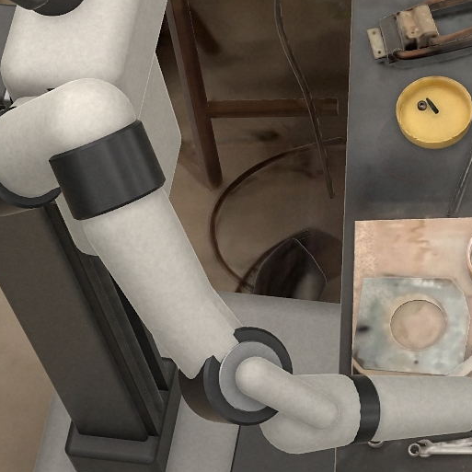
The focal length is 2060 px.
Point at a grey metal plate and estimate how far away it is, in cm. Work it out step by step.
Position in the image: (369, 337)
Edges: (357, 319), (469, 328)
Size in the image = √((469 - 357)² + (328 - 319)²) = 112 px
Real size ≈ 12.7 cm
Distance from the camera = focal length · real size / size in the image = 2060 · 12.7 / 112 = 233.6 cm
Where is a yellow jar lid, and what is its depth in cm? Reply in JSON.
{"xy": [454, 112], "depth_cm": 246.6}
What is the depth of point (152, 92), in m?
2.144
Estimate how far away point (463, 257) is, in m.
2.361
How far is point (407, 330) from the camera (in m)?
2.319
